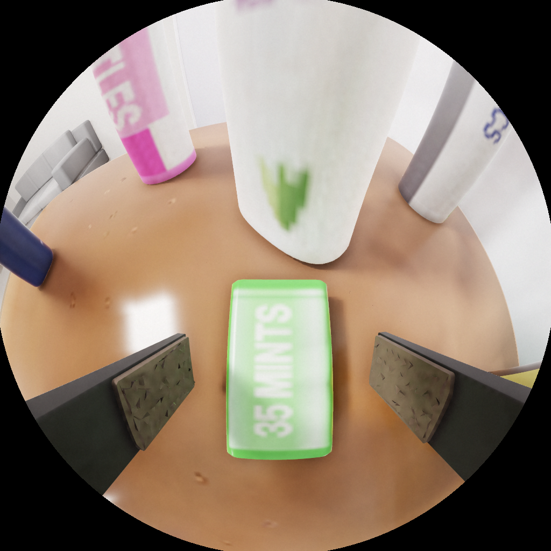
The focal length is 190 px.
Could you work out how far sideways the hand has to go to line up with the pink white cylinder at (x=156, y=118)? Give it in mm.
Left 106 millimetres

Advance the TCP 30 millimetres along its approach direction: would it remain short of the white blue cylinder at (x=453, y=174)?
No

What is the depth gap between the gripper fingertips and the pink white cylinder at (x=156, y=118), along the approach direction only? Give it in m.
Approximately 0.027 metres

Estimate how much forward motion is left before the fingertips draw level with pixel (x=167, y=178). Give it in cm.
Approximately 8.4 centimetres

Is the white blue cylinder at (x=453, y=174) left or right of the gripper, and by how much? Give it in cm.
Right 14.0 centimetres

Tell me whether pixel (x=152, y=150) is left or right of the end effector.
Left

